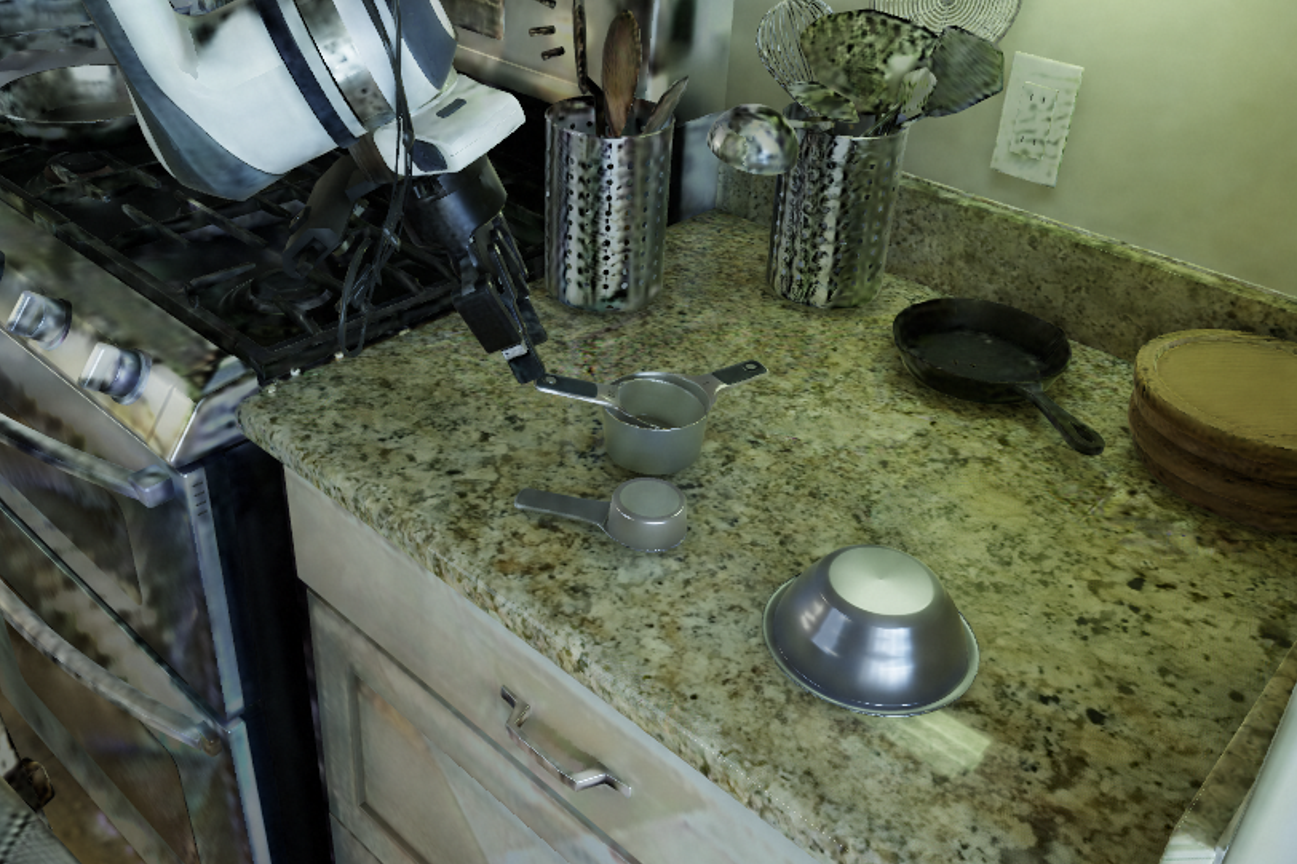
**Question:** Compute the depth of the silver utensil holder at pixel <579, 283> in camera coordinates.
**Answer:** ~113.3 centimetres

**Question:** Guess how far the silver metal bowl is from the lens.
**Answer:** ~71.5 centimetres

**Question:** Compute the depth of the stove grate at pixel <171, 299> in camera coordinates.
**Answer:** ~108.8 centimetres

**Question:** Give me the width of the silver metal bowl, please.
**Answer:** ~11.2 centimetres

